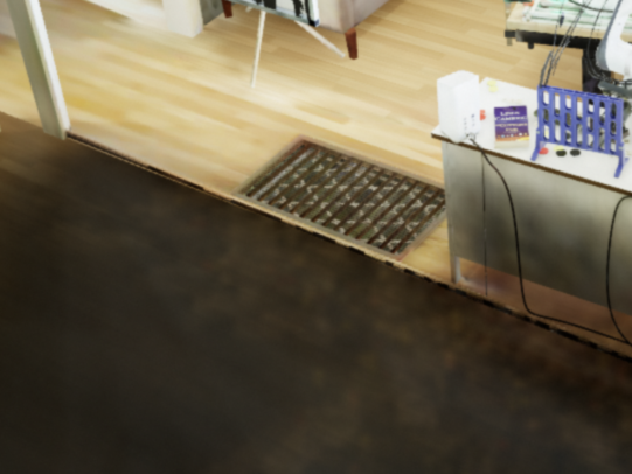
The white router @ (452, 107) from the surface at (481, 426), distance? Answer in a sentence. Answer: In the real scene, the white router @ (452, 107) and the surface at (481, 426) are separated by 0.98 m, point to point.
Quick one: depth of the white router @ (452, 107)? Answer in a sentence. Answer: The depth of the white router @ (452, 107) is 4.46 m.
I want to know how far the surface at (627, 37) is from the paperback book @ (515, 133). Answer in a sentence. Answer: The 3D distance between the surface at (627, 37) and the paperback book @ (515, 133) comes to 0.57 m.
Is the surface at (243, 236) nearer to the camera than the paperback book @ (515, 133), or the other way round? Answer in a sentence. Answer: Looking at the paperback book @ (515, 133) and the surface at (243, 236), the camera sits closer to the paperback book @ (515, 133).
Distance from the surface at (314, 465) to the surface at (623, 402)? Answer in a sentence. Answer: A string stretched from the surface at (623, 402) to the surface at (314, 465) would measure 0.97 m.
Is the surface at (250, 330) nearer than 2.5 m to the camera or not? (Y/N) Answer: N.
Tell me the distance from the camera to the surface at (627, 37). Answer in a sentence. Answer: The surface at (627, 37) has a depth from the camera of 4.73 m.
